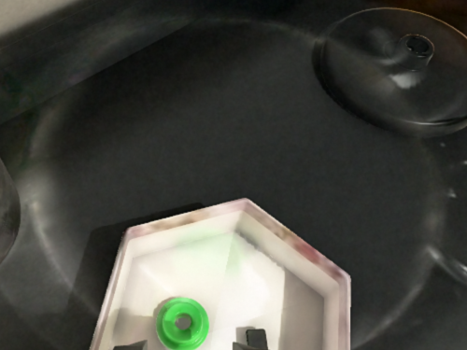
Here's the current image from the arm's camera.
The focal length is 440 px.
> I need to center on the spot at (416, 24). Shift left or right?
right
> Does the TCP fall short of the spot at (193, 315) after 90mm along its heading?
No.
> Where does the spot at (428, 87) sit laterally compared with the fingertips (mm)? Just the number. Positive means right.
200
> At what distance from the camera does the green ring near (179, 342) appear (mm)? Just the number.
261
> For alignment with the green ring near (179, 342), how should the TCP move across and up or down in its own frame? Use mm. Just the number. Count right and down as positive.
[-5, 10]
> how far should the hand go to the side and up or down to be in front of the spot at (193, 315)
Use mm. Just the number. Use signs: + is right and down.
[3, -4]
